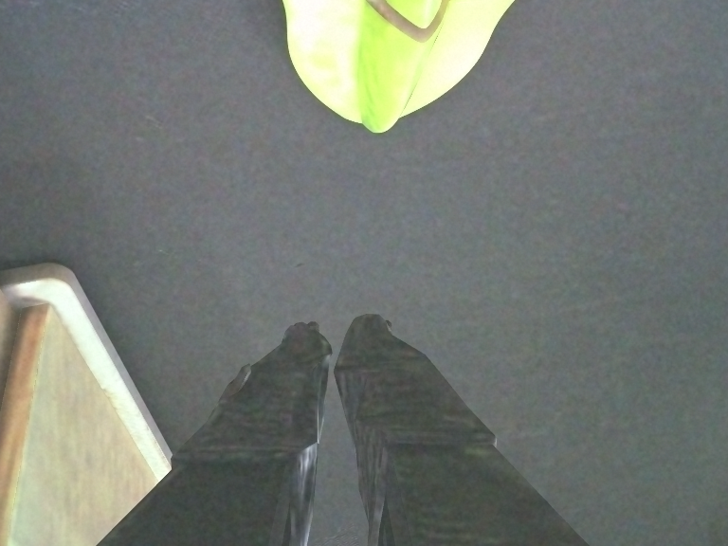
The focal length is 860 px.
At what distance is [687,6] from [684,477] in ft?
0.797

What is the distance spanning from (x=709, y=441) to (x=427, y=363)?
31.2cm

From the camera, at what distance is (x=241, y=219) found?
0.255 meters

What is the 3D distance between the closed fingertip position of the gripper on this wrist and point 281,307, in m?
0.168

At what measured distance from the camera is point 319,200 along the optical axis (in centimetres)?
25.3

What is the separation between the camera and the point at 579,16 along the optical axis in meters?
0.220

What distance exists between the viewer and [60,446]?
0.802 feet

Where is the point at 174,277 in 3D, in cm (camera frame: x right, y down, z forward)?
(-5.9, 0.1, 26.8)

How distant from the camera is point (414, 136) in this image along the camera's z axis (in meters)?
0.241

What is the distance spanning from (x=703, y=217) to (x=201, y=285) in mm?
160

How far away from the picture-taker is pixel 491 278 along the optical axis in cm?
28.6

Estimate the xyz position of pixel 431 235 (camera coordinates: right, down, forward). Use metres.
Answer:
(0.021, -0.012, 0.269)

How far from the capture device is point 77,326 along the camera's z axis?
0.265m

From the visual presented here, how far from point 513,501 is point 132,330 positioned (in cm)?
22.2

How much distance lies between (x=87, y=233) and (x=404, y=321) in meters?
0.109

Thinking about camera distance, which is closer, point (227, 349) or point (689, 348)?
point (227, 349)

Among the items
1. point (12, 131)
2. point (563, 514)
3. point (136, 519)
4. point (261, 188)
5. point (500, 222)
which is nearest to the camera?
point (136, 519)

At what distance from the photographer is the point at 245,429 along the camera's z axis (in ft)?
0.304

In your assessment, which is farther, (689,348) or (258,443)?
(689,348)

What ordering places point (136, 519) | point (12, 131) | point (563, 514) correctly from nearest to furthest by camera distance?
point (136, 519) < point (12, 131) < point (563, 514)

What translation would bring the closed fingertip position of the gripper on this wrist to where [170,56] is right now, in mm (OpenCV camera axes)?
(-44, -62, 96)

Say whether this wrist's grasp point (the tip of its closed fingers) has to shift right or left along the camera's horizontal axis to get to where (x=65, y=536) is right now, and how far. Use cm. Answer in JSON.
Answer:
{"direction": "left", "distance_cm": 7.8}

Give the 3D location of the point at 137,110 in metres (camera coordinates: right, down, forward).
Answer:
(-0.059, -0.042, 0.224)

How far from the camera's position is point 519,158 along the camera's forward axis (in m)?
0.251

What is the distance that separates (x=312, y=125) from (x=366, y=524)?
0.729 feet

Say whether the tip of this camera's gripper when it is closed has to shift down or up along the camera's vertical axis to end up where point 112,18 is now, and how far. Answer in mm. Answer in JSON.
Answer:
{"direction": "up", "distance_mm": 69}

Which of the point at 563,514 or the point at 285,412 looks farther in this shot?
the point at 563,514
